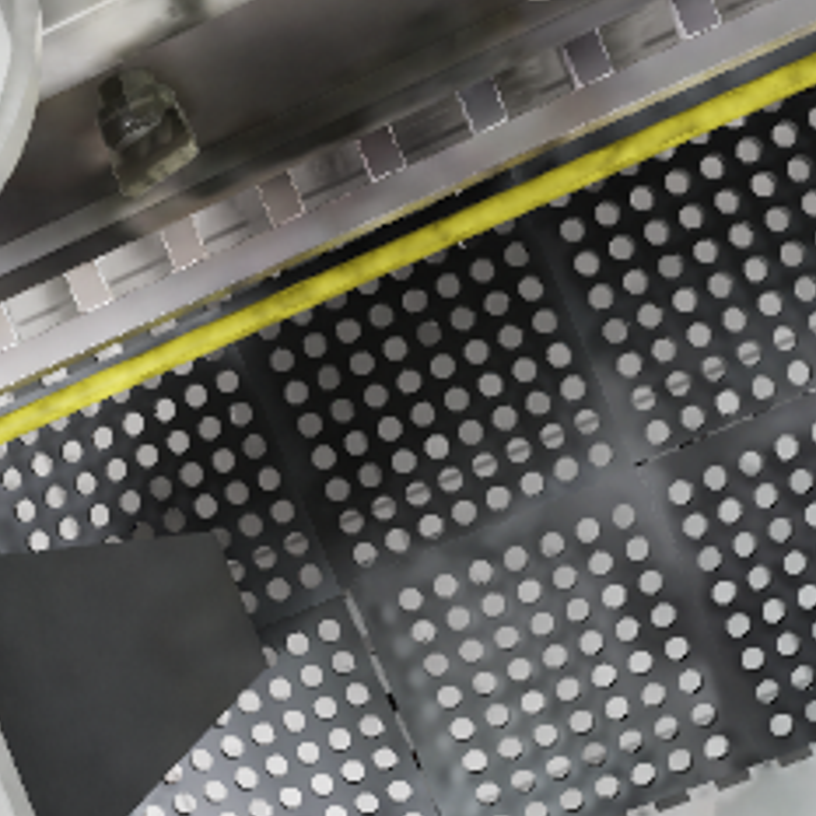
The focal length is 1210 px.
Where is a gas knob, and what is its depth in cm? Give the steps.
Location: (138, 131)
Opposite edges: (120, 70), (163, 178)
Span in the image = sqrt((163 - 120)^2 + (178 - 70)^2) = 116 px
True span ≈ 4.4 cm
Depth = focal length * true span / span in the image = 1210 * 4.4 / 116 = 45.9 cm
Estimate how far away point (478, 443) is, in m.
1.137
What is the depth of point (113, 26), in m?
0.392
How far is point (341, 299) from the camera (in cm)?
115.8
